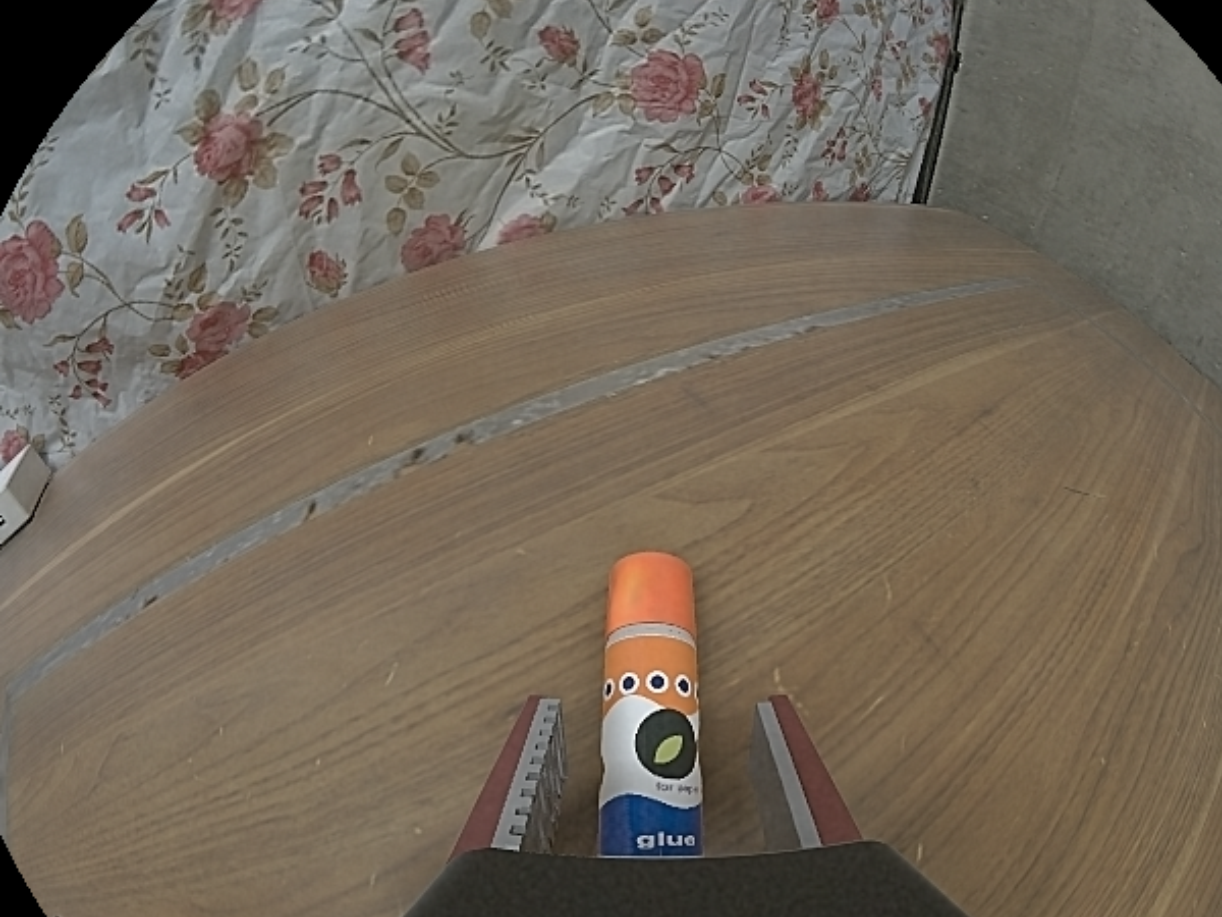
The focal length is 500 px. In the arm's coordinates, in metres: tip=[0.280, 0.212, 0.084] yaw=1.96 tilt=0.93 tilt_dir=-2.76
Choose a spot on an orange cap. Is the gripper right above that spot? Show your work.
Orange cap: pixel (636, 581)
Going straight down, the gripper lands at: (656, 756)
Gap right in the image ≈ -0.006 m
Gap up in the image ≈ 0.051 m
Image right, in the arm's axes = (cos(yaw), sin(yaw)) = (cos(1.96), sin(1.96)) = (-0.379, 0.925)
Image up, in the arm's axes = (-sin(yaw), cos(yaw)) = (-0.925, -0.379)
Move = gap right × image right + gap up × image up = -0.006 × (-0.379, 0.925) + 0.051 × (-0.925, -0.379) = (-0.045, -0.025) m
Goal = tip + move = (0.280, 0.212) + (-0.045, -0.025) = (0.235, 0.187) m
Length of the move = √((-0.045)² + (-0.025)²) = 0.051 m
Lined up (within 0.02 m)? 0.051 ≥ 0.02, so no
